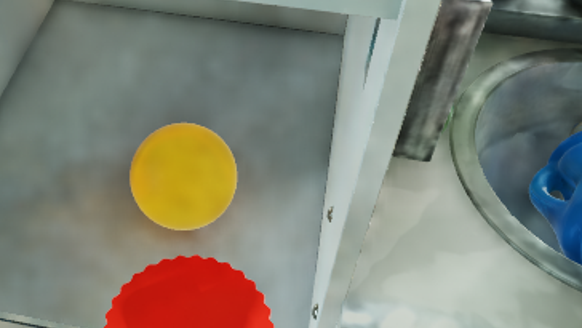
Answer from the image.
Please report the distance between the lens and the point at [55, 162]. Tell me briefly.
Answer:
0.430 m.
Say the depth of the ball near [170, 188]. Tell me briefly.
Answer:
Roughly 0.362 m from the viewpoint.
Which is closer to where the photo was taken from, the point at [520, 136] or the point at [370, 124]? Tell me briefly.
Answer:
The nearer one is the point at [370, 124].
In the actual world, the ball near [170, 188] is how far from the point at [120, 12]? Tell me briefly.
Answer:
Approximately 0.229 m.
